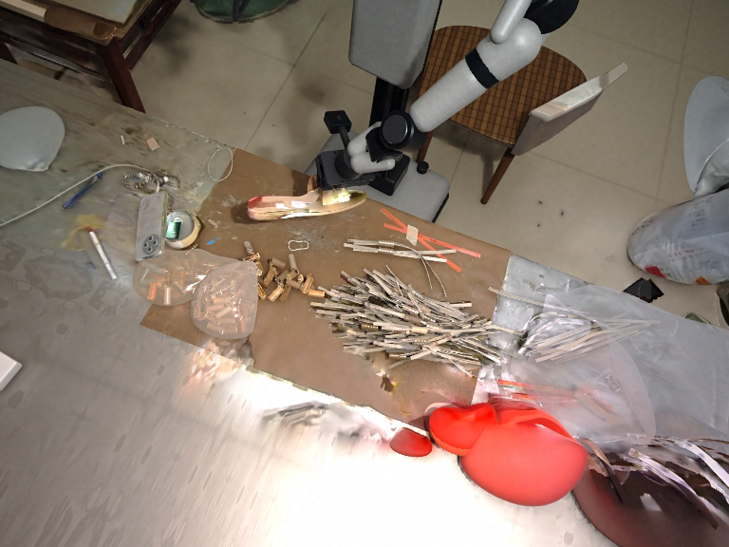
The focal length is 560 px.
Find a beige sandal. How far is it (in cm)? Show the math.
Position in the image: (351, 199)
Opposite edges: (248, 201), (363, 191)
Span in the image = sqrt((363 - 248)**2 + (201 - 191)**2) = 115 px
Real span ~ 24.2 cm
Depth = focal length * real span / span in the image = 560 * 24.2 / 115 = 117.8 cm
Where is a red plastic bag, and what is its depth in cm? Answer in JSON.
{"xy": [496, 441], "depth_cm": 103.9}
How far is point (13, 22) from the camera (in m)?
1.91
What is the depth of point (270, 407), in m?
1.11
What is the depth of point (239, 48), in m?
2.40
